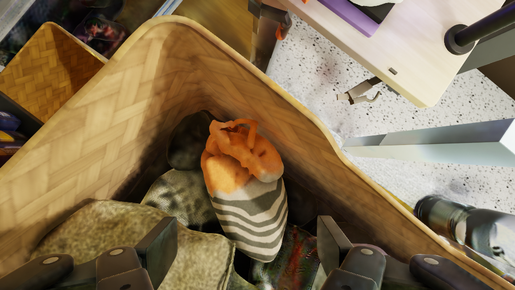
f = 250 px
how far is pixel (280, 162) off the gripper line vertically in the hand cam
According to the wrist camera, pixel (280, 162) sits relative to the claw's center line at 30 mm up.
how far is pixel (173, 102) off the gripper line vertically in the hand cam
According to the wrist camera, pixel (173, 102) sits relative to the claw's center line at 76 mm up.
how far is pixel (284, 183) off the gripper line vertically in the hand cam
According to the wrist camera, pixel (284, 183) sits relative to the claw's center line at 8 mm up.
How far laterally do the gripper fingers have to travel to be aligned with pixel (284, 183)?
Measured left/right from the fingertips, pixel (284, 183) sits 29 mm right.
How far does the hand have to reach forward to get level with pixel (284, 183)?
The remaining forward travel before the fingers are even with pixel (284, 183) is 76 mm.
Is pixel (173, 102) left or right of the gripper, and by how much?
The lateral offset of pixel (173, 102) from the gripper fingertips is 61 mm left.
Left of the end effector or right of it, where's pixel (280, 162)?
To line up with pixel (280, 162), the gripper must shift right.
